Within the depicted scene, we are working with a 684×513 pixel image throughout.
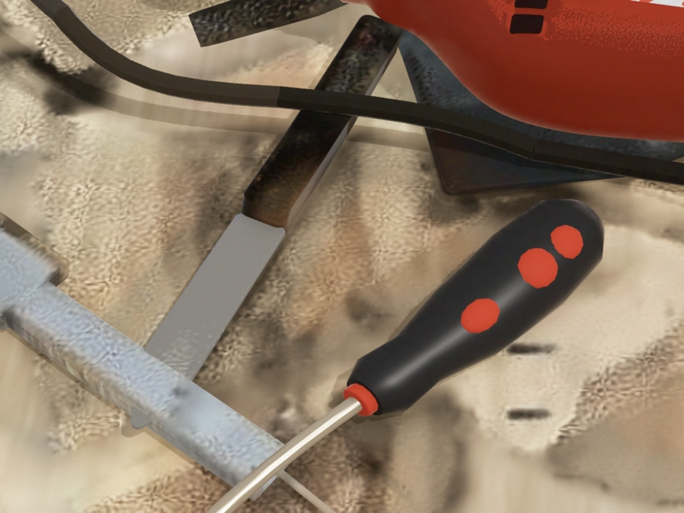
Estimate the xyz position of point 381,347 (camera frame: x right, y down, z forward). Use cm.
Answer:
(1.1, 2.6, 66.3)

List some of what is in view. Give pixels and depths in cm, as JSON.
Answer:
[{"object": "black power cord", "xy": [495, 134], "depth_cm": 71.8}, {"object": "black handled knife", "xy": [305, 144], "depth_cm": 72.1}, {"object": "metal caliper", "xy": [2, 269], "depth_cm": 70.9}]

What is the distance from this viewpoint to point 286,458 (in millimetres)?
645

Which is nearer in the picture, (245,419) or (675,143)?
(245,419)

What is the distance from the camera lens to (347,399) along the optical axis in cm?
65.7

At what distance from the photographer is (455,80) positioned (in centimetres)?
75.1

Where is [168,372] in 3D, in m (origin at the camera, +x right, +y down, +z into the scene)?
(-0.050, 0.034, 0.673)

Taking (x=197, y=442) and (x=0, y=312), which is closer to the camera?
(x=197, y=442)

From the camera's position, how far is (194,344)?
68.0 cm

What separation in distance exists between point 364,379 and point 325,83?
0.124 metres

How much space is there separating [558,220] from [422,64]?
0.327 ft

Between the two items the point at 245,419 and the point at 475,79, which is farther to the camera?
the point at 475,79

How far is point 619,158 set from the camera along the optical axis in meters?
0.713

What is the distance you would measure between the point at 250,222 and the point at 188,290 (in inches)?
1.27

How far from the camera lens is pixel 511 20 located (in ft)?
2.290

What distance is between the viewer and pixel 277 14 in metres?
0.788

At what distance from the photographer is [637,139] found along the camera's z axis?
2.385ft

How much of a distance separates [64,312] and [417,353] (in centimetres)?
11.1
